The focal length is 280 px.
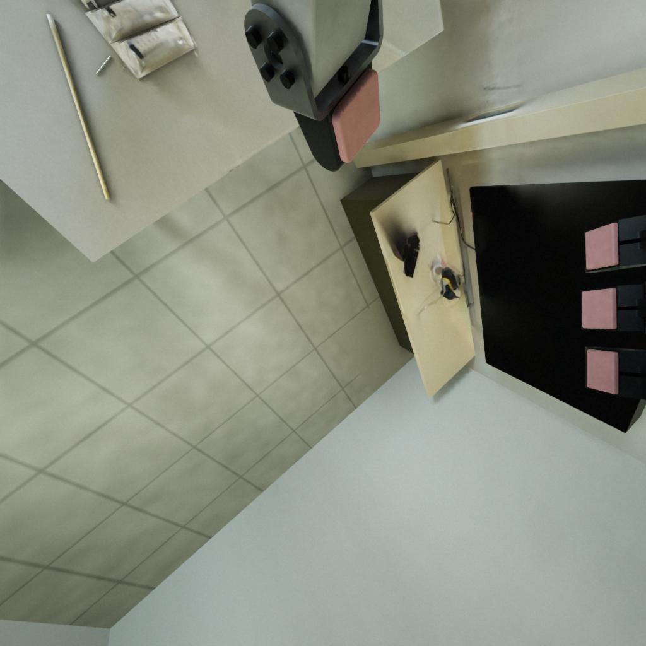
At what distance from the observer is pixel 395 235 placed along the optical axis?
1142 mm

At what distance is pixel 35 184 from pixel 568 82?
3.787 feet

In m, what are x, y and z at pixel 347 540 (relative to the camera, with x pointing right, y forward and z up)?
(0.137, 1.561, -1.233)

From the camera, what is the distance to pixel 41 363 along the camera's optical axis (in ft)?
3.64

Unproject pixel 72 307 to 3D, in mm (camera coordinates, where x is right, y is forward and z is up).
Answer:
(-990, 1093, 61)

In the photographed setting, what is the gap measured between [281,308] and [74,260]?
0.88m

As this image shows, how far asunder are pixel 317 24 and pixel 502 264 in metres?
1.17

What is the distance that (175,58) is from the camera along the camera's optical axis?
43.2 cm

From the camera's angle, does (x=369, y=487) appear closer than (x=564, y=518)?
No

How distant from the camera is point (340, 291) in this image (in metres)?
1.68

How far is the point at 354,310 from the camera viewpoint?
1787mm

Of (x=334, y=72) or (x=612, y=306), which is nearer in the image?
(x=334, y=72)

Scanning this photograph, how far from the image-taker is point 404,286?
1274 mm

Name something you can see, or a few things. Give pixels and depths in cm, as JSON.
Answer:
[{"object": "thin tan stick", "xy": [86, 133], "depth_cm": 41.3}]

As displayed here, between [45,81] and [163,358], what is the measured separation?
1.14 metres

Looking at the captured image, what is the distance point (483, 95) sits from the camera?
85.7cm

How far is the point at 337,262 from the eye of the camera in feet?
5.24

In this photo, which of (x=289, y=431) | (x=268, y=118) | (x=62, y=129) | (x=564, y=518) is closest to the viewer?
(x=62, y=129)
